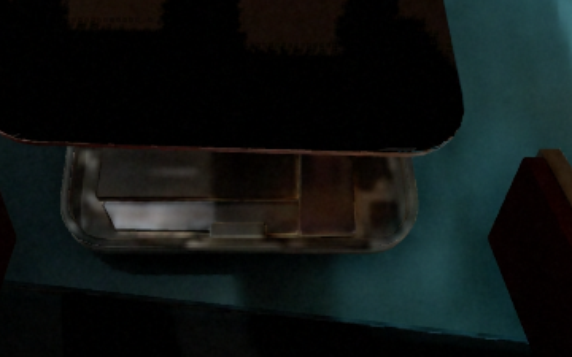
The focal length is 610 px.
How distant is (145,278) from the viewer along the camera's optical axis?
0.134 metres

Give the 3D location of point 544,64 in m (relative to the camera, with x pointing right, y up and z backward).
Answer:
(0.066, 0.030, -0.163)

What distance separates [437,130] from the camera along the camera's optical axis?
0.321ft

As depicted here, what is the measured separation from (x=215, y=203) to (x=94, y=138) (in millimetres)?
49

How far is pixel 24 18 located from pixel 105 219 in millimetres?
52

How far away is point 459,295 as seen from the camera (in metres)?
0.139

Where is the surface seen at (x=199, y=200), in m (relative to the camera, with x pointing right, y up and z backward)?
(-0.019, -0.005, -0.135)

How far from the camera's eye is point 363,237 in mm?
137

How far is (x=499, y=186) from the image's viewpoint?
0.149 m

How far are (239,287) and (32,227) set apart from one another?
48mm

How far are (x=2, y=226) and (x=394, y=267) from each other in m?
0.082

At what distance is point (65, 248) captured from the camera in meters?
0.135

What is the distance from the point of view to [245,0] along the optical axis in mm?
101

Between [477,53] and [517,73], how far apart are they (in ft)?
0.036

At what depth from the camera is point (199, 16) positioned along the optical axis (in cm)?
9.9

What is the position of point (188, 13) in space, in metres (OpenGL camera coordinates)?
(-0.016, 0.027, -0.099)

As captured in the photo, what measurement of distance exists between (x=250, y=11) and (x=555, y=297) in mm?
66

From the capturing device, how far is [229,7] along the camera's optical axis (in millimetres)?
100
